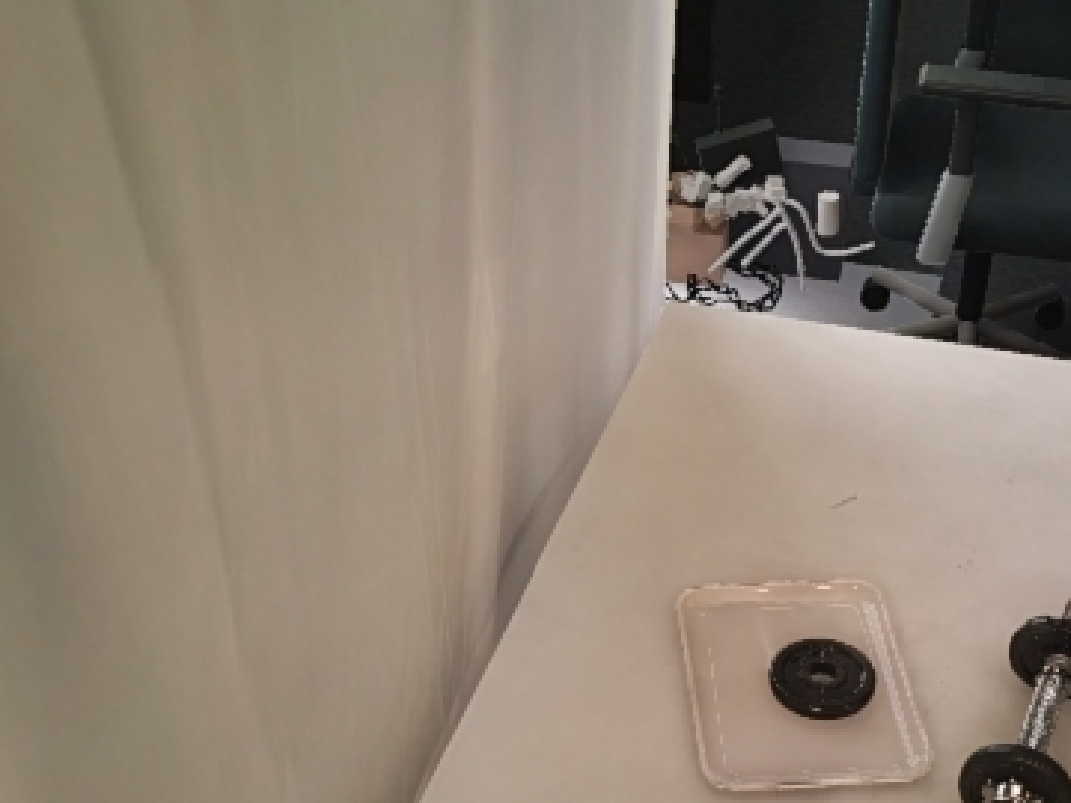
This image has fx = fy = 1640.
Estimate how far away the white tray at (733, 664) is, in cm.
145.2
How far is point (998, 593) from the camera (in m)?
1.56
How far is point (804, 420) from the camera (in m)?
1.78
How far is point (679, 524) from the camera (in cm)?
162.3
